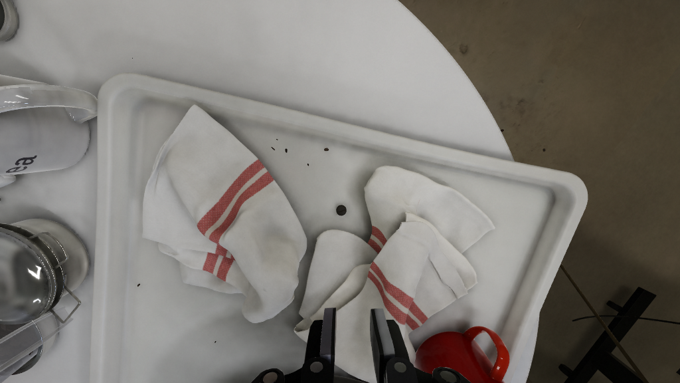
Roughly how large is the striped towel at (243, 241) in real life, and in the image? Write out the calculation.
Actual size ~ 15.7 cm
Edge pixels: (155, 159), (294, 289)
Size in pixels = sqrt((294 - 155)**2 + (289 - 159)**2) = 190 px
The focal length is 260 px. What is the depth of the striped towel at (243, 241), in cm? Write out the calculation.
Depth = focal length * actual size / size in pixels = 260 * 15.7 / 190 = 21.5 cm
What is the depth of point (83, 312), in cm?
29.2
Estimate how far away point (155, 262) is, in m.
0.275
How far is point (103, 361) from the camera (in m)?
0.273
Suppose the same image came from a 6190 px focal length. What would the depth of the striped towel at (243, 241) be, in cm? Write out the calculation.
Depth = focal length * actual size / size in pixels = 6190 * 15.7 / 190 = 511.5 cm
